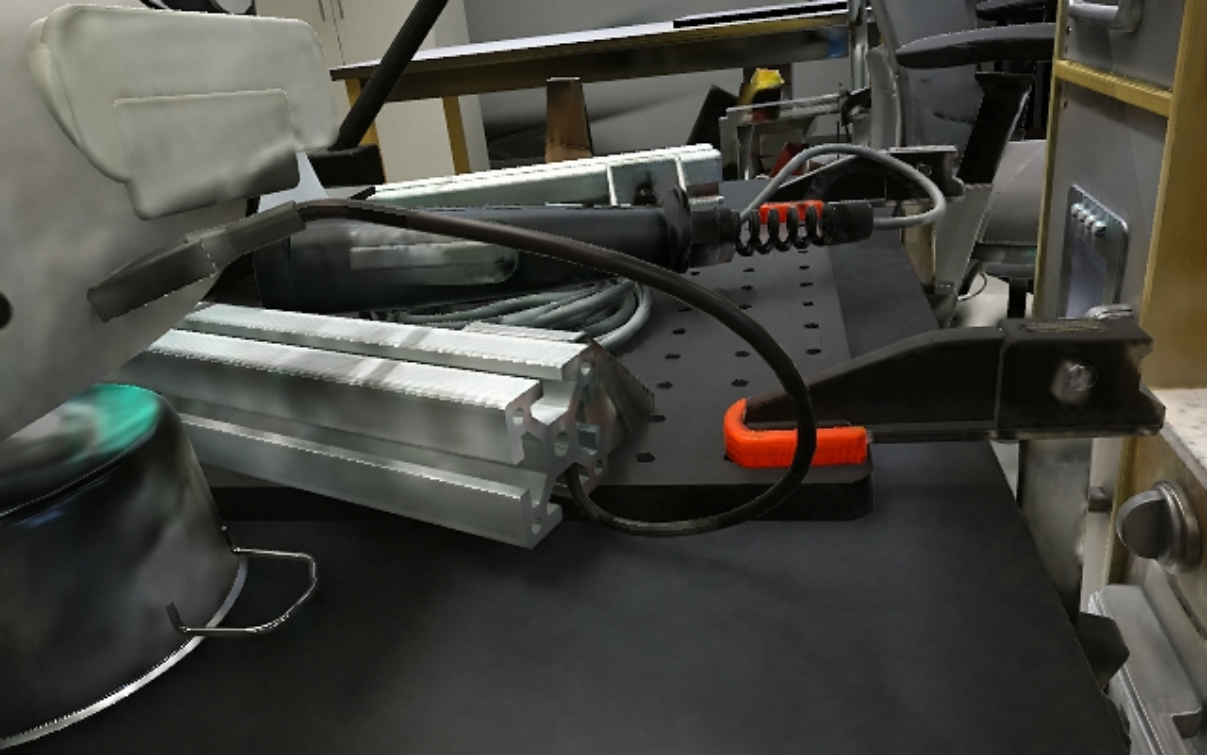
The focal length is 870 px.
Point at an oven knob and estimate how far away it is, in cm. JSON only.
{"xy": [1158, 529], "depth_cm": 52.1}
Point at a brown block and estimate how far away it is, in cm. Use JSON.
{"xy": [574, 144], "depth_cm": 73.4}
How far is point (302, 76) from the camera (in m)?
0.21
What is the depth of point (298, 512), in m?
0.26
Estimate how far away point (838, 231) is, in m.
0.37
